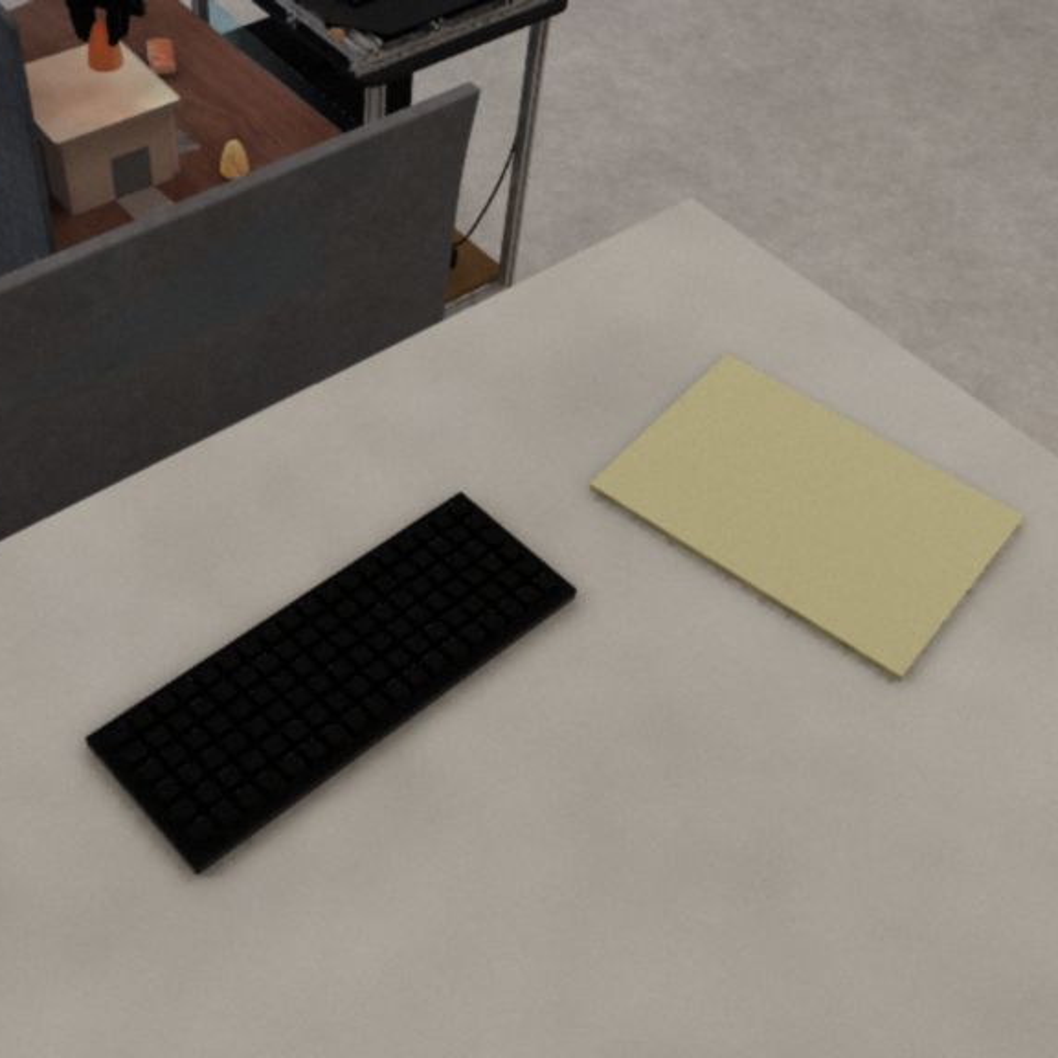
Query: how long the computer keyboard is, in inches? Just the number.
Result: 13.9
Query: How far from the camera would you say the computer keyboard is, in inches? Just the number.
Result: 37.4
